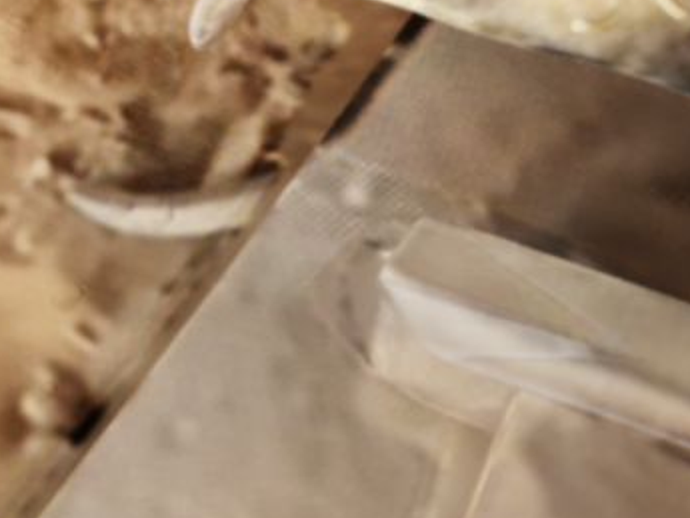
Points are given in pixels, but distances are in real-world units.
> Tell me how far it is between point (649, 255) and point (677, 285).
9 millimeters
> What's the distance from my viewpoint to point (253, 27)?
378 millimeters
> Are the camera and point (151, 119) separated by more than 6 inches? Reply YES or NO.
YES
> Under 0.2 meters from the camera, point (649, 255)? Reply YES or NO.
NO
